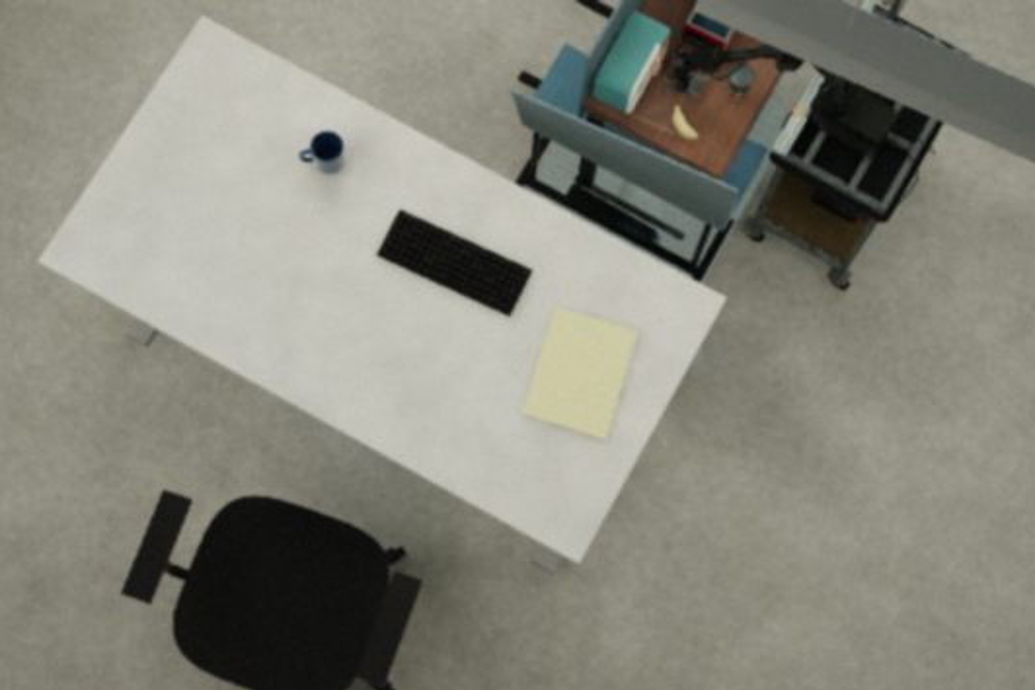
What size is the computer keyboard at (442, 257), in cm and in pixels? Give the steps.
True size ≈ 36.0 cm
Opposite edges: (387, 232), (522, 293)
Size in pixels = sqrt((522 - 387)^2 + (293 - 232)^2) = 148 px
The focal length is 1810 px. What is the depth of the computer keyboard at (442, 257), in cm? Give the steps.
Depth = focal length * true size / size in pixels = 1810 * 36.0 / 148 = 440.3 cm
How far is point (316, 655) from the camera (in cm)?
439.0
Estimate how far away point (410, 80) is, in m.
5.305
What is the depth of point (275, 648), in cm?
439.2
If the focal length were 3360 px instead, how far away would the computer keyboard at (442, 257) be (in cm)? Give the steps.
Depth = focal length * true size / size in pixels = 3360 * 36.0 / 148 = 817.3 cm
